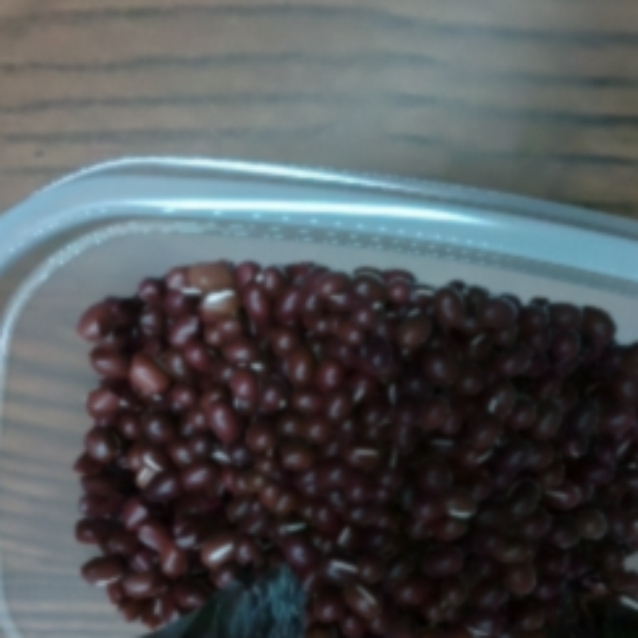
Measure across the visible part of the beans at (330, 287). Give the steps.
Physical size ≈ 1.7 cm
Edge pixels: (298, 294), (378, 278)
Size in the image = √((378 - 298)² + (294 - 278)²) = 82 px
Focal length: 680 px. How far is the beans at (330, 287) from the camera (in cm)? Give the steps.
Distance = focal length · physical size / size in the image = 680 · 1.7 / 82 = 14.1 cm
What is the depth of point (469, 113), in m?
0.175
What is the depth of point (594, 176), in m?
0.178
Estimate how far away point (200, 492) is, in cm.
16.6
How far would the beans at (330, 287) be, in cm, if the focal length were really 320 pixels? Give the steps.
Distance = focal length · physical size / size in the image = 320 · 1.7 / 82 = 6.6 cm
